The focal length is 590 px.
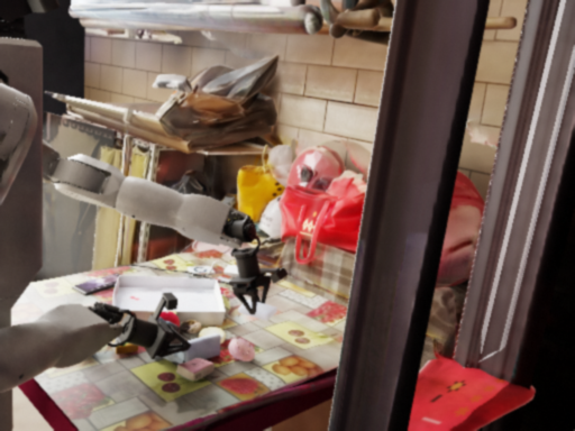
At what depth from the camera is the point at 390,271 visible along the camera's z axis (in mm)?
1082

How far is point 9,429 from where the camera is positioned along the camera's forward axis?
1.169m

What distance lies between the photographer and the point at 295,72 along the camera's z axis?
99.68 inches

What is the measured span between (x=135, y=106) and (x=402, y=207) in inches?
92.10

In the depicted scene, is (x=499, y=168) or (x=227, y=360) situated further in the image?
(x=499, y=168)

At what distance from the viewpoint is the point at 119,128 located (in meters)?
2.647

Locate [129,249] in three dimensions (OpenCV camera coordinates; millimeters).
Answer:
(-719, 156, 2672)

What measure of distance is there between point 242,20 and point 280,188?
0.735 meters

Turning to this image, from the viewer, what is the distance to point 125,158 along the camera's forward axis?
7.810ft

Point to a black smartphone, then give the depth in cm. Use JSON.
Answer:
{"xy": [96, 286], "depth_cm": 175.4}

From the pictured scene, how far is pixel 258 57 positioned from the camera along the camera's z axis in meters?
2.683

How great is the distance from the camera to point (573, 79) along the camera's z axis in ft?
4.531

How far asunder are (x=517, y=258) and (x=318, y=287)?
2.477 feet

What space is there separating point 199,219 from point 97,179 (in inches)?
11.04

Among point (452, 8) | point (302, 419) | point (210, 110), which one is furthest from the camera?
point (210, 110)

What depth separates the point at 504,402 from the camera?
4.773ft

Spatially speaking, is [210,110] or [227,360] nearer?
[227,360]

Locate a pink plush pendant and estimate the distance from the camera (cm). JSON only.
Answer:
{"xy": [242, 349], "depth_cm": 139.8}

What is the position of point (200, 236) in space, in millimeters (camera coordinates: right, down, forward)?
(-221, 53, 1490)
